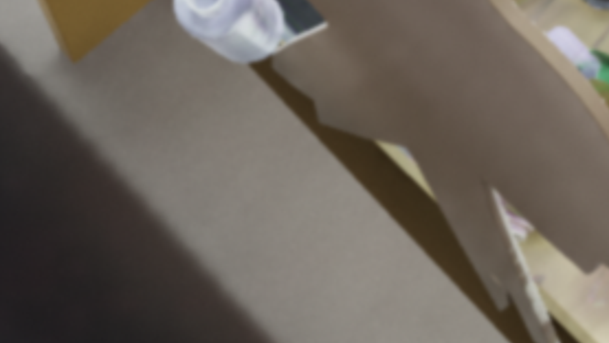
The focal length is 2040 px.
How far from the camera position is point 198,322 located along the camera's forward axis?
1.416 meters

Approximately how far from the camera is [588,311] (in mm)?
653

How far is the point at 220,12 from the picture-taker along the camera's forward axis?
24.82 inches

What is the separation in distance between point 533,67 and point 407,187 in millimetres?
517

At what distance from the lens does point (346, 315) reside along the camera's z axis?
141.3 centimetres

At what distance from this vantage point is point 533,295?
1.981ft

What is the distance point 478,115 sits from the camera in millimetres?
495

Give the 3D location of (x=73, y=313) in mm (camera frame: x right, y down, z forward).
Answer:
(-161, 99, 1422)

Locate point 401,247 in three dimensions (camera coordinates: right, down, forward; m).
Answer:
(0.068, 0.053, 1.425)

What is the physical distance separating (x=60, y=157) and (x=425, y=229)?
0.531 m

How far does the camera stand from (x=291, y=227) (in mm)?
1433

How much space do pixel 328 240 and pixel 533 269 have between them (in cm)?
77.3

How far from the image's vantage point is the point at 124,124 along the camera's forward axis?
4.792ft

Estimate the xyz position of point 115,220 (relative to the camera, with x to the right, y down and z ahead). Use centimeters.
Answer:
(-13.4, 3.5, 144.0)

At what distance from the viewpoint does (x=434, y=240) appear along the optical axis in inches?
38.64
